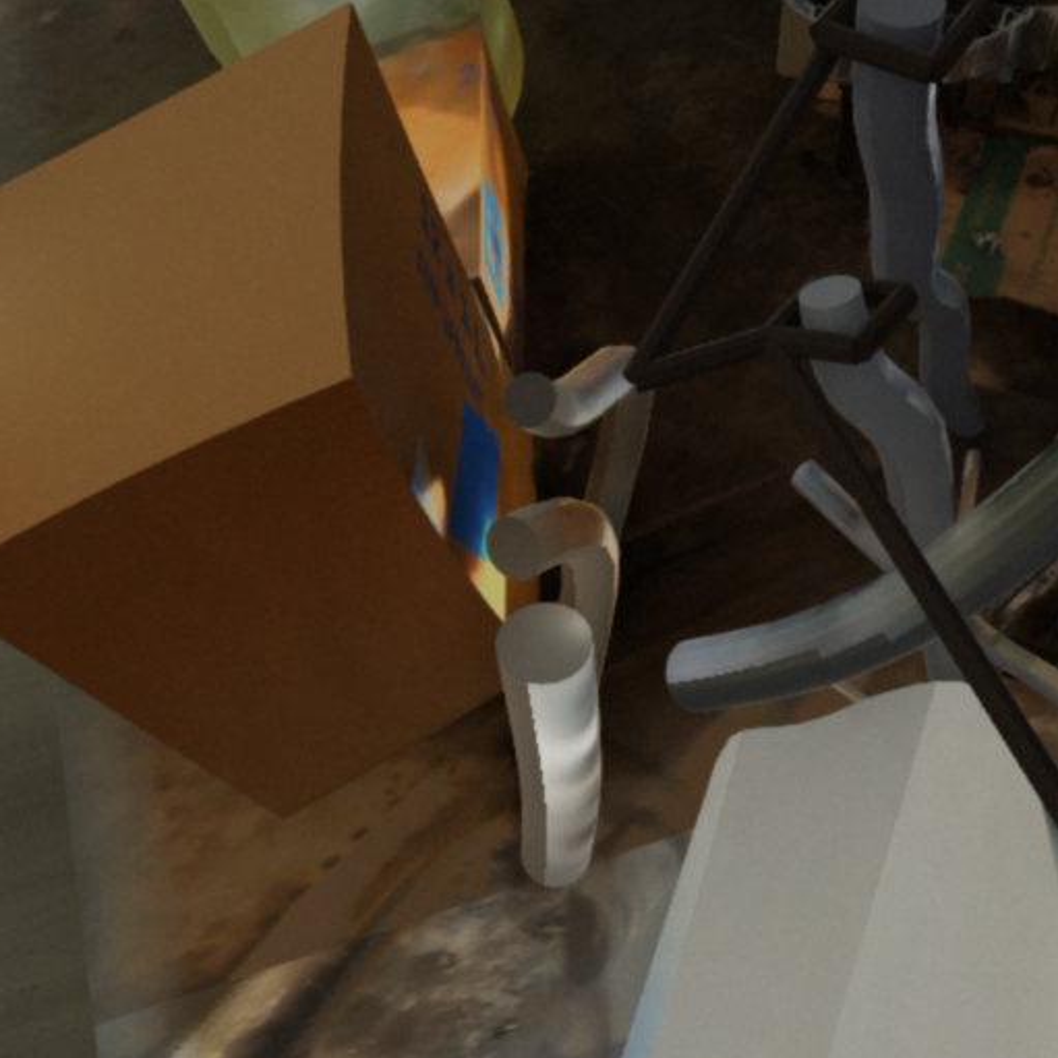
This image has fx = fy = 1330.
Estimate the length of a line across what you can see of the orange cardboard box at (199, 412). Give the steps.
Actual size ≈ 58.1 cm
Edge pixels: (63, 153), (383, 761)
Size in the image = √((383 - 63)² + (761 - 153)²) = 687 px
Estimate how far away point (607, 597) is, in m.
1.054
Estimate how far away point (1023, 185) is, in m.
1.438
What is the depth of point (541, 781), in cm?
98.7
